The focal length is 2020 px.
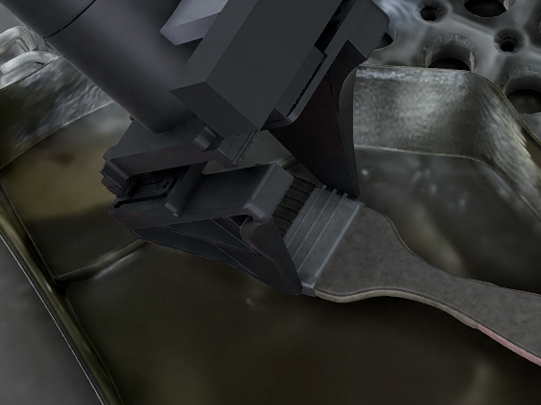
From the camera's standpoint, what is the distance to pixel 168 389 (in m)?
0.820

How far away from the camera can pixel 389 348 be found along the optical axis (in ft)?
2.687

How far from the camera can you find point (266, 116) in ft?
2.155

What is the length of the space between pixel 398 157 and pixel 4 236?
17.2cm

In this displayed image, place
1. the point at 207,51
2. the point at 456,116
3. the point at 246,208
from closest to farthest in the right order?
1. the point at 207,51
2. the point at 246,208
3. the point at 456,116

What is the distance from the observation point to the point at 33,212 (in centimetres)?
85.8

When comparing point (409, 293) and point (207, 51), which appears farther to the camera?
point (409, 293)

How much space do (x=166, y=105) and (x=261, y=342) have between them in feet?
0.444

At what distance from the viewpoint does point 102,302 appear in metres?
0.842

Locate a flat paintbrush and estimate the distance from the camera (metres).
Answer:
(333, 242), 0.825 metres

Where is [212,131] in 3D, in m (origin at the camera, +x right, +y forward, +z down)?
(-0.021, 0.717, -0.025)

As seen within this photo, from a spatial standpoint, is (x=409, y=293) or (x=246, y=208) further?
(x=409, y=293)

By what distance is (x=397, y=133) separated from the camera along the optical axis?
85.9cm

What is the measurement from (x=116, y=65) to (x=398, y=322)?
17.6cm

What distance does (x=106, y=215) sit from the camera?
854 mm

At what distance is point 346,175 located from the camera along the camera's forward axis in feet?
2.696

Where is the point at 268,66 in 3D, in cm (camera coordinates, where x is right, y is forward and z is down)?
(-0.1, 65.9, -4.4)

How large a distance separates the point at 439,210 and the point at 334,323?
68 millimetres
